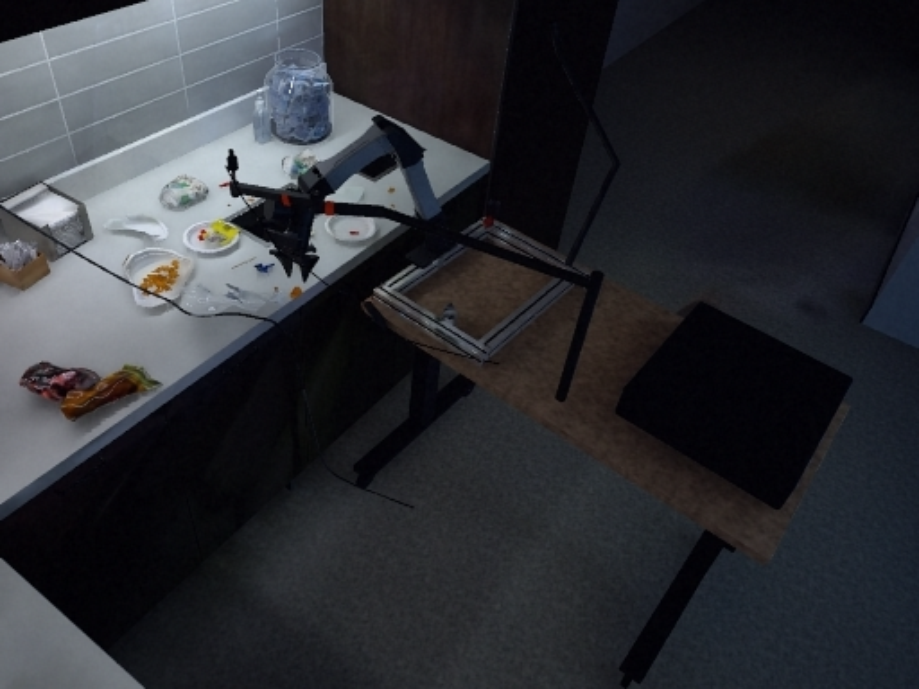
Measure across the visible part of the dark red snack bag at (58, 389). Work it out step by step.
Real span ≈ 8.0 cm
Opposite edges: (56, 403), (62, 368)
Span in pixels = √((62 - 56)² + (403 - 368)²) = 36 px
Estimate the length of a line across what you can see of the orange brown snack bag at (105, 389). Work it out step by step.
Real span ≈ 20.3 cm
Opposite edges: (59, 408), (148, 373)
Span in pixels = √((148 - 59)² + (408 - 373)²) = 96 px
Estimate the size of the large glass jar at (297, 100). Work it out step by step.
Real span ≈ 31.2 cm
Opposite edges: (297, 48), (297, 145)
Span in pixels = 145 - 48 = 97 px
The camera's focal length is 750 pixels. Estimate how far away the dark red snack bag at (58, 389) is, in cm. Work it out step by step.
Distance from the camera = focal length · real span / span in pixels = 750 · 8.0 / 36 = 166.7 cm
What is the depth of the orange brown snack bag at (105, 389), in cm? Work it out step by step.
Distance from the camera = focal length · real span / span in pixels = 750 · 20.3 / 96 = 158.6 cm
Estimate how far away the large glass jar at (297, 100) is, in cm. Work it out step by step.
Distance from the camera = focal length · real span / span in pixels = 750 · 31.2 / 97 = 241.2 cm
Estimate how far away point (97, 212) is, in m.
2.132
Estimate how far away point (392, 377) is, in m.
2.773
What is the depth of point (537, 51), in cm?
251.1
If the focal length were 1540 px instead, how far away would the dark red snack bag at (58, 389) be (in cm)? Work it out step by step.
Distance from the camera = focal length · real span / span in pixels = 1540 · 8.0 / 36 = 342.2 cm
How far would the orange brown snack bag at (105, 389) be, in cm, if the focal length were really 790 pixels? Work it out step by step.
Distance from the camera = focal length · real span / span in pixels = 790 · 20.3 / 96 = 167.1 cm
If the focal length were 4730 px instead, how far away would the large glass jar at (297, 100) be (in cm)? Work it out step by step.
Distance from the camera = focal length · real span / span in pixels = 4730 · 31.2 / 97 = 1521.4 cm
